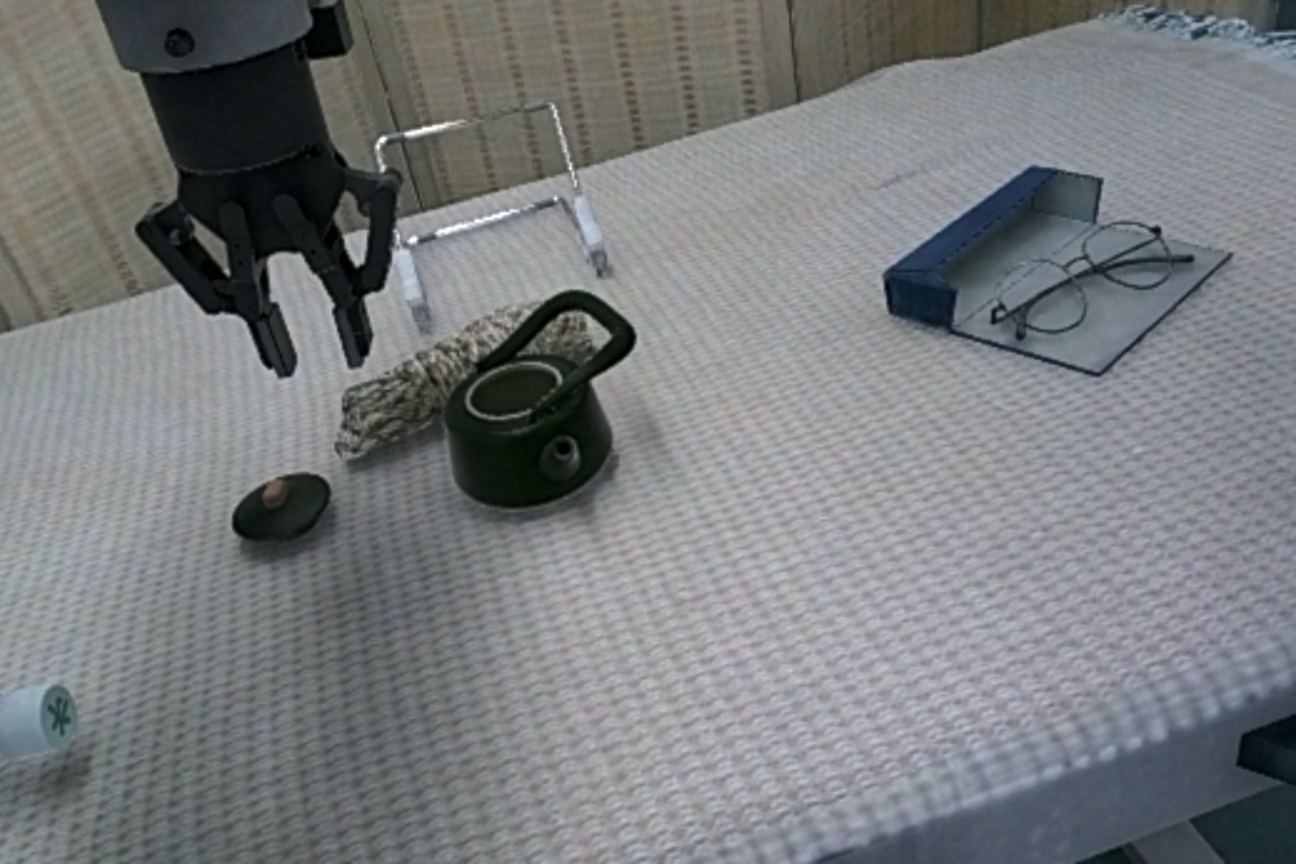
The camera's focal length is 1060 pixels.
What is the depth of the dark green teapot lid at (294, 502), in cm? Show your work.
True span ≈ 6.0 cm
Edge pixels: (234, 533), (329, 486)
Span in pixels = √((329 − 234)² + (533 − 486)²) = 106 px
Distance = focal length × true span / span in pixels = 1060 × 6.0 / 106 = 60.0 cm
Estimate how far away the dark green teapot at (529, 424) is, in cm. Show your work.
True span ≈ 13.6 cm
Edge pixels: (462, 492), (631, 323)
Span in pixels = √((631 − 462)² + (492 − 323)²) = 239 px
Distance = focal length × true span / span in pixels = 1060 × 13.6 / 239 = 60.3 cm
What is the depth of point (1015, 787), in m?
0.414
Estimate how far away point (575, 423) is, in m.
0.584
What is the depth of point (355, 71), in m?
1.123
